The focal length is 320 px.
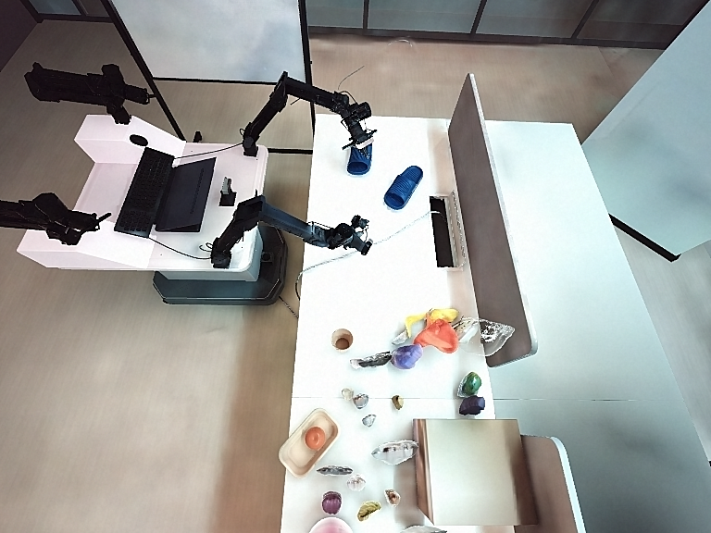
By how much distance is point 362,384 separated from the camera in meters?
1.127

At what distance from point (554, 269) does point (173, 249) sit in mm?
1600

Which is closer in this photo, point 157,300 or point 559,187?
point 559,187

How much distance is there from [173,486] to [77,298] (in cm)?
128.0

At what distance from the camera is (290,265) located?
213.7cm

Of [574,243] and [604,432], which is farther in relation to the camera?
[574,243]

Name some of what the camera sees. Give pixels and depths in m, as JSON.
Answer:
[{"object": "beige tray", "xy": [298, 462], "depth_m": 1.016}, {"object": "clear plastic bag", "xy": [487, 341], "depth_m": 0.976}, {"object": "blue slipper", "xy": [406, 186], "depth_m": 1.431}, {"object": "keyboard", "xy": [147, 178], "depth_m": 1.374}, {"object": "beige box", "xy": [469, 466], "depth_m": 0.879}]

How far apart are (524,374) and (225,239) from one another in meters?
1.177

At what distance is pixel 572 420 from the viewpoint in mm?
1105

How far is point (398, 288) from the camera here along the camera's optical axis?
129.2 cm

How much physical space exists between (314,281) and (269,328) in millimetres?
813

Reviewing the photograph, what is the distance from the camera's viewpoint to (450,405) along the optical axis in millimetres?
1109

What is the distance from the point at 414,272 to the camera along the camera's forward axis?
1.325 meters

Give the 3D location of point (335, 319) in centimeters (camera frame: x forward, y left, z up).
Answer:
(122.5, 7.7, -20.5)

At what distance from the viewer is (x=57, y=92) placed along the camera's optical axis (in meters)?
1.288

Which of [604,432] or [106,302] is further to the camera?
[106,302]

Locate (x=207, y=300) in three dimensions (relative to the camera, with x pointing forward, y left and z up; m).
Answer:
(1.892, 0.879, -0.201)

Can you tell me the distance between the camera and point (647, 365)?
1199mm
